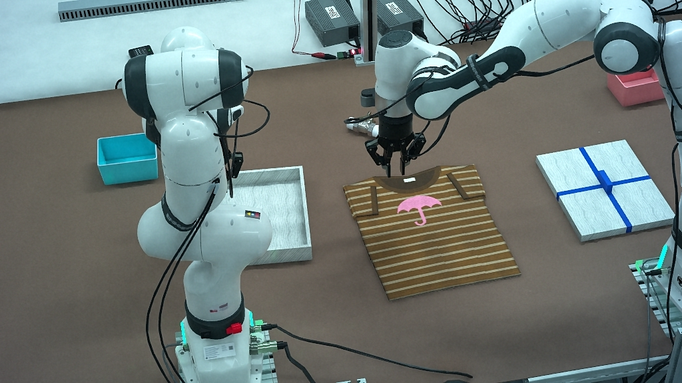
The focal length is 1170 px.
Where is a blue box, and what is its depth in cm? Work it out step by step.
Position in the image: (136, 148)
Edges: (124, 135), (130, 182)
Size in pixels = sqrt((130 - 124)^2 + (182 - 135)^2) = 47 px
True size: about 12.5 cm
Depth = focal length * true size / size in pixels = 1170 * 12.5 / 47 = 311.2 cm
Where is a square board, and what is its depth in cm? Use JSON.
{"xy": [614, 181], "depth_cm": 283.5}
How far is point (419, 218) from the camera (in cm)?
278.2
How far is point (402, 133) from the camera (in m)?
2.531
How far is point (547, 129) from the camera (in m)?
3.024
